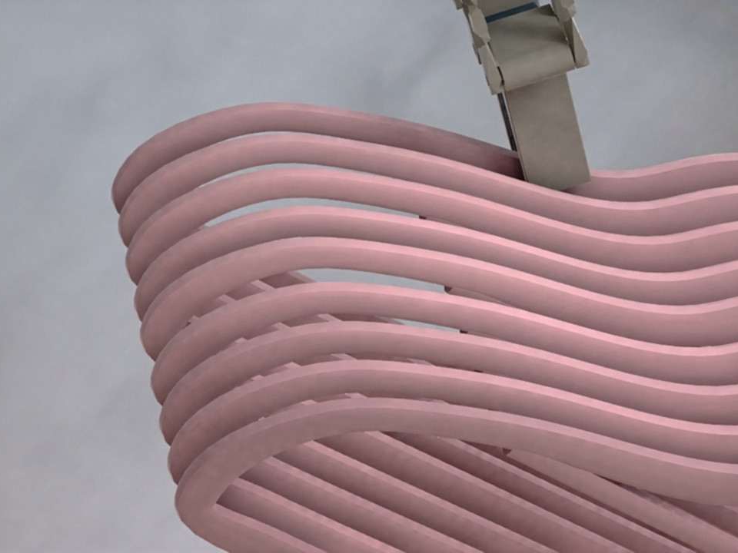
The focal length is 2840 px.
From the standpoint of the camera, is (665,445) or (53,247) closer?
(665,445)

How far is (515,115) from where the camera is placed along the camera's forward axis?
35.22 inches

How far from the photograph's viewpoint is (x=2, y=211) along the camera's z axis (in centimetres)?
126.1

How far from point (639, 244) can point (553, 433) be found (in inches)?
5.19

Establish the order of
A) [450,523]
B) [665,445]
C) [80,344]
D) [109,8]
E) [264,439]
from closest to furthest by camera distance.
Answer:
[264,439] < [665,445] < [450,523] < [109,8] < [80,344]

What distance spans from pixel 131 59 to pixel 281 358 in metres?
0.454

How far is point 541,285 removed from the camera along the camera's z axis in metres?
0.851

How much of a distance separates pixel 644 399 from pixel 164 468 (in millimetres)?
559

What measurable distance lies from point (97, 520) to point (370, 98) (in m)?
0.259

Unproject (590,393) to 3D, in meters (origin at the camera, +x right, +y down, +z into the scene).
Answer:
(0.064, 0.034, 0.826)

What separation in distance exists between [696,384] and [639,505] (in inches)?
2.65

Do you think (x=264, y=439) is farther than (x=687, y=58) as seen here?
No

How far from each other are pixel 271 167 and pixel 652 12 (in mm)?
184

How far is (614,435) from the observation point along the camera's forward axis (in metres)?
0.812

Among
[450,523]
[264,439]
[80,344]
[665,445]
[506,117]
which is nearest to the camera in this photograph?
[264,439]

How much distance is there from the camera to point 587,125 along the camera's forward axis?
4.239 feet

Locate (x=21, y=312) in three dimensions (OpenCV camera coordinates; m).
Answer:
(-0.158, 0.016, 1.293)

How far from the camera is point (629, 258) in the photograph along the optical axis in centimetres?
89.9

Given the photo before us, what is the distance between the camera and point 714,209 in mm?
919

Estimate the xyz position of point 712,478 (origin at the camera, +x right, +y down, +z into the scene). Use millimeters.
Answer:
(97, 57, 802)

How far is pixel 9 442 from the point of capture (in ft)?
4.372

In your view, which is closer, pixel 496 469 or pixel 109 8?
pixel 496 469

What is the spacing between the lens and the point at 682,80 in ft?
4.224
